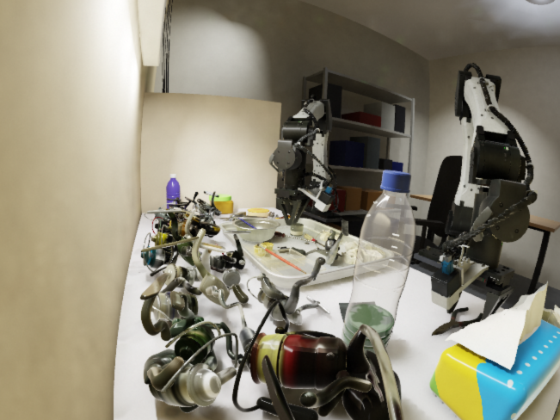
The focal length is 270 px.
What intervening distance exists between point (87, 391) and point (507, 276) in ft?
1.618

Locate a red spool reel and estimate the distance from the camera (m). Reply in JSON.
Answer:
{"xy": [372, 386], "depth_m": 0.179}

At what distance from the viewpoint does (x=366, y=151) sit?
246.3 centimetres

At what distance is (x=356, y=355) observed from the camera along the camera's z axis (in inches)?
7.97

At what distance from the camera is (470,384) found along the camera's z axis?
0.161 metres

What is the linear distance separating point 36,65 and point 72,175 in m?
0.114

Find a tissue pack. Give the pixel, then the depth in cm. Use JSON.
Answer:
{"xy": [484, 410], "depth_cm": 13.7}

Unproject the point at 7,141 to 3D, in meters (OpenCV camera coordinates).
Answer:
(-0.129, -0.034, 0.078)

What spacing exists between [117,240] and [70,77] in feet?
1.059

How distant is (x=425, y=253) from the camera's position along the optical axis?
0.603 meters

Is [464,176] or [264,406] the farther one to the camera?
[464,176]

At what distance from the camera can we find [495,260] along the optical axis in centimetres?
29.3

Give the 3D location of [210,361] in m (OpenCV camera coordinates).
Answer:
(-0.074, 0.157, 0.244)

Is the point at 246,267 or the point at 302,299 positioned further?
the point at 246,267

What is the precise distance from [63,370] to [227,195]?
3.271 ft

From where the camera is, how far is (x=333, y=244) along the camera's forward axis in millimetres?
593

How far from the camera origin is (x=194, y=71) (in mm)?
1972

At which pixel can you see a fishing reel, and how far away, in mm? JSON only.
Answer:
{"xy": [162, 310], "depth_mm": 310}

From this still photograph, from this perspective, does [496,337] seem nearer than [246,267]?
Yes

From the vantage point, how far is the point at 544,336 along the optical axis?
0.177 meters
